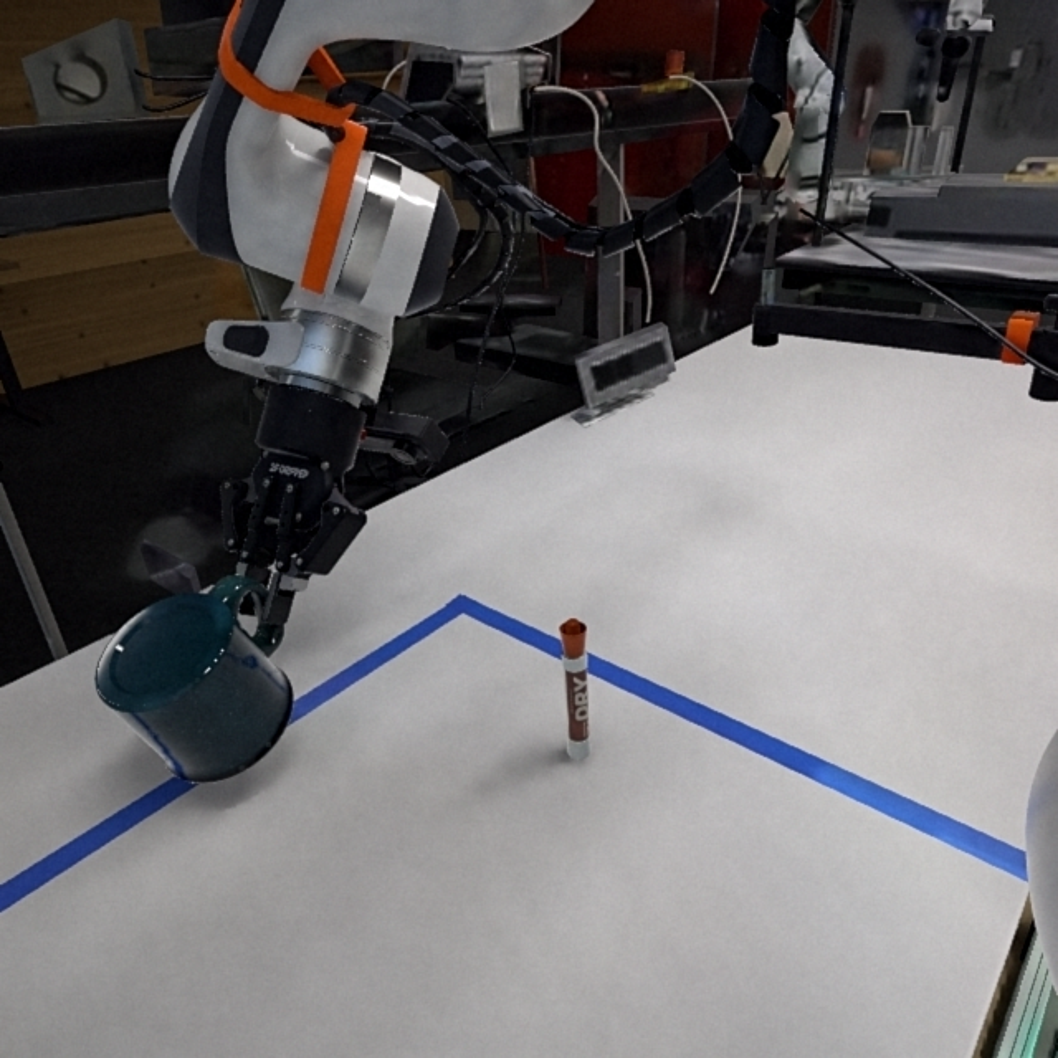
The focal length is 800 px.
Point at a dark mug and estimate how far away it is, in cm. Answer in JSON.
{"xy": [200, 700], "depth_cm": 51.1}
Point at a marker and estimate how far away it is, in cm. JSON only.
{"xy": [574, 693], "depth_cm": 57.3}
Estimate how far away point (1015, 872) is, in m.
0.50
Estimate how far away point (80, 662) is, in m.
0.76
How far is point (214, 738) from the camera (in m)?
0.53
